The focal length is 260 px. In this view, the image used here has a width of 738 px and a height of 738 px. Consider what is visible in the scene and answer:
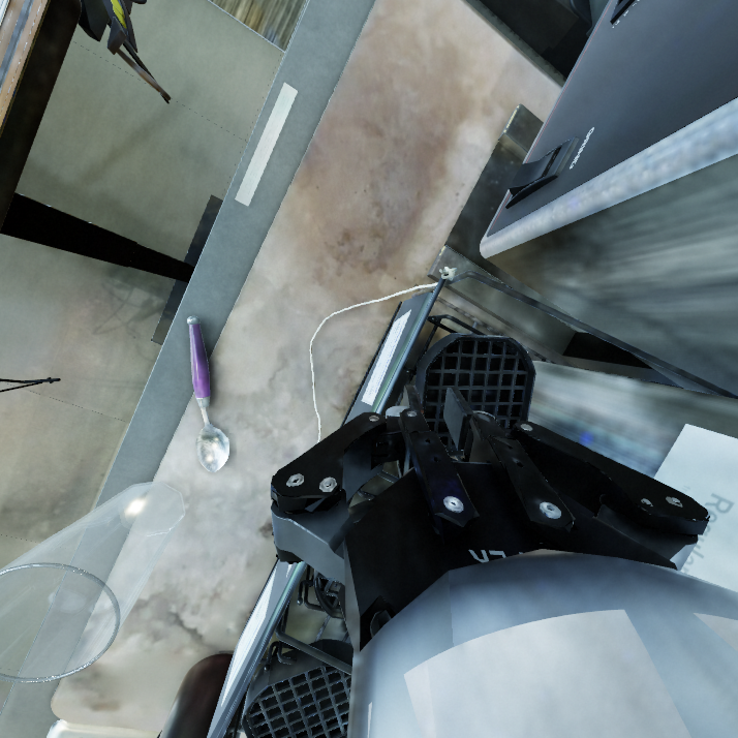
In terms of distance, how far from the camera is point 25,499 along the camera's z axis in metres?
1.115

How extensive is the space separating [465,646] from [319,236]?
311 millimetres

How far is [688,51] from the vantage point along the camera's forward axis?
3.22 inches

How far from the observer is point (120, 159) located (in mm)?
934

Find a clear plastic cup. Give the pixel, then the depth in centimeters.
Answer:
(93,574), 19.7 centimeters

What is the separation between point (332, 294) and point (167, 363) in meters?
0.191

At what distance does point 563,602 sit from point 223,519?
0.380m

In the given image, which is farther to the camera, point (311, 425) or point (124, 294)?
point (124, 294)

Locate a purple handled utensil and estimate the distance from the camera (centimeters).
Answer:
(208, 449), 30.4 centimeters

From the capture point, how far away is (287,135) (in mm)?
260

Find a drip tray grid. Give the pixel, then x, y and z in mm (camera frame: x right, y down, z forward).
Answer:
[473, 371], at (90, 1, 214)

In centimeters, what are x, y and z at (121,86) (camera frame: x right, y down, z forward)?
(-85.7, -99.0, 89.3)

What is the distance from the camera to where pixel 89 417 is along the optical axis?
3.563 feet

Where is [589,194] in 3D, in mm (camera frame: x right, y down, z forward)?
(94, -74, 102)

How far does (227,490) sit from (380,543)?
12.50 inches

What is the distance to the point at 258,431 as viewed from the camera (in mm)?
310

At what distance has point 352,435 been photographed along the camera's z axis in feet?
0.346

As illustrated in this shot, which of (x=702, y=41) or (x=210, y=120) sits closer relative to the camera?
(x=702, y=41)

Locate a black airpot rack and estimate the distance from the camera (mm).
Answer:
(375,381), 250 mm

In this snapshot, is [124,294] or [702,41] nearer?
[702,41]

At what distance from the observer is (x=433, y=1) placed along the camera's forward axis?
0.248 metres
